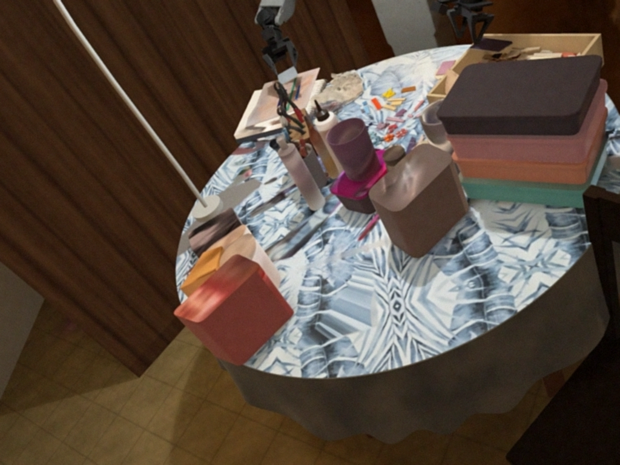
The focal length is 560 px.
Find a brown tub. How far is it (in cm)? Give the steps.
Pixel: (411, 200)
Opposite edges: (386, 231), (455, 168)
Apparent size = sqrt((455 - 386)**2 + (231 - 168)**2) = 93 px
Physical size ~ 20.2 cm
Depth = focal length * physical size / apparent size = 560 * 20.2 / 93 = 121.6 cm
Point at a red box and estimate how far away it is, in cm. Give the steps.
Pixel: (257, 312)
Opposite edges: (202, 343), (269, 278)
Apparent size = sqrt((269 - 202)**2 + (343 - 278)**2) = 93 px
Physical size ~ 21.0 cm
Depth = focal length * physical size / apparent size = 560 * 21.0 / 93 = 126.5 cm
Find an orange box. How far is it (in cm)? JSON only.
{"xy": [526, 172], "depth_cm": 114.3}
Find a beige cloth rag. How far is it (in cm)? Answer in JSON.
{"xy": [345, 93], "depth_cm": 181.3}
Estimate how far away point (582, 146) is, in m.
1.025
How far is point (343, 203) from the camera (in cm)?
142.7
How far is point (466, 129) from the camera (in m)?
1.130
